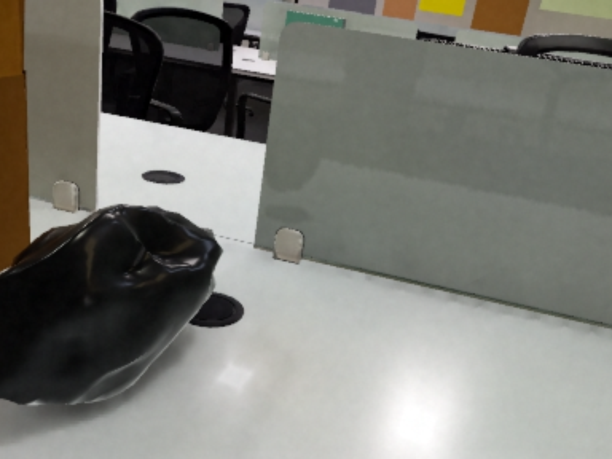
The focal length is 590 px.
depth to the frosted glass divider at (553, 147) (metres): 0.689
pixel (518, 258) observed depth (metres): 0.741
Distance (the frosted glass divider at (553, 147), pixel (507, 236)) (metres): 0.120
